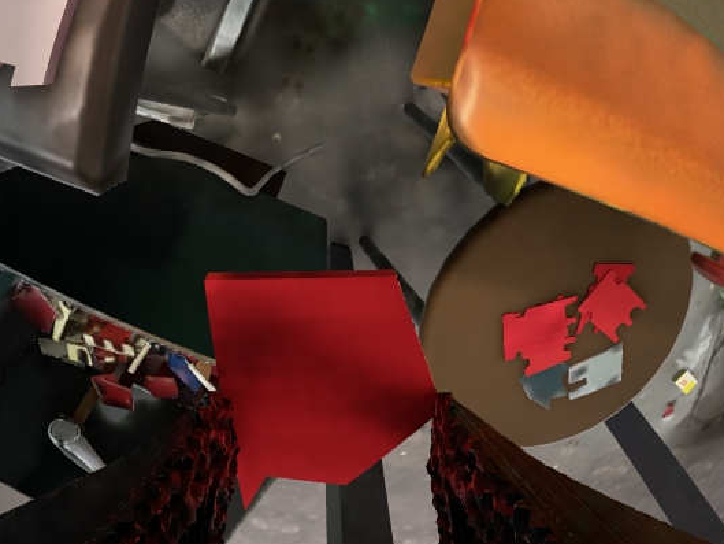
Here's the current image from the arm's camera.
| forward gap from the gripper tips along the tool axis to the small pale pink component seen at (14, 30) | 4 cm |
| forward gap from the gripper tips along the tool axis to the light grey component seen at (598, 373) | 26 cm |
| gripper-frame vertical shift to the small pale pink component seen at (14, 30) | up 9 cm |
| the light grey component seen at (598, 373) lateral side relative to the gripper | right |
| the small pale pink component seen at (14, 30) horizontal side vs hand | left |
